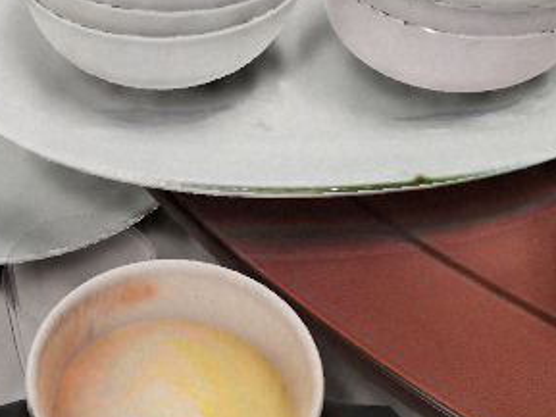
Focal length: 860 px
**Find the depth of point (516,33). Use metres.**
Its depth is about 0.338 m.

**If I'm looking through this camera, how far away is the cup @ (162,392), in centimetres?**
I'd say 22.4 cm.

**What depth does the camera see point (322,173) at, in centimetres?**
Around 32.2 cm.

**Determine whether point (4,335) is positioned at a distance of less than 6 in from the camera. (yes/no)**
No

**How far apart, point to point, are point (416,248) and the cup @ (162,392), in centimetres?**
I get 14.6 cm.

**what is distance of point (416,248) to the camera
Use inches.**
13.4 in, roughly.

